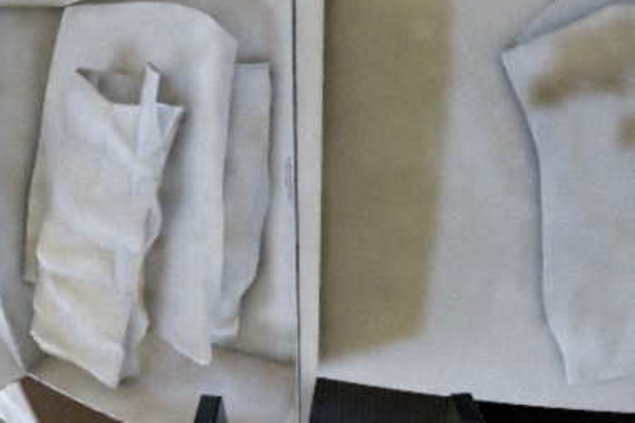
The off-center distance of the white cloth at (87, 259) from the gripper centerline is 200mm left.
Measured at the fingertips, my distance to pixel (443, 340) is 254mm.
Relative to the gripper's fingertips, pixel (420, 40) is positioned 71mm right, 142mm up and 211mm forward.
In the gripper's forward direction, the gap from the tips to the white cloth at (87, 259) measures 184mm.
